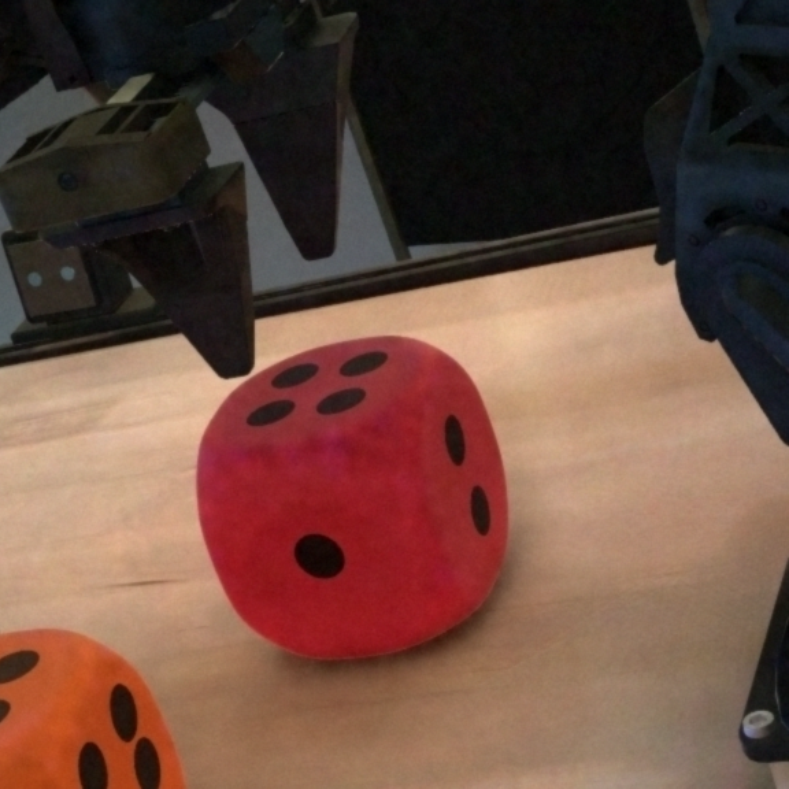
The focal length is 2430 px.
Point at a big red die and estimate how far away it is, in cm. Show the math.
Pixel: (337, 474)
Edge pixels: (315, 348), (391, 651)
Span in the image = √((391 - 315)² + (651 - 348)²) = 312 px
True span ≈ 10.7 cm
Distance = focal length × true span / span in the image = 2430 × 10.7 / 312 = 83.3 cm
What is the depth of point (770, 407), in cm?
61.5
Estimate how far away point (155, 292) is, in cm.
72.9
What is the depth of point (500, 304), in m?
1.022
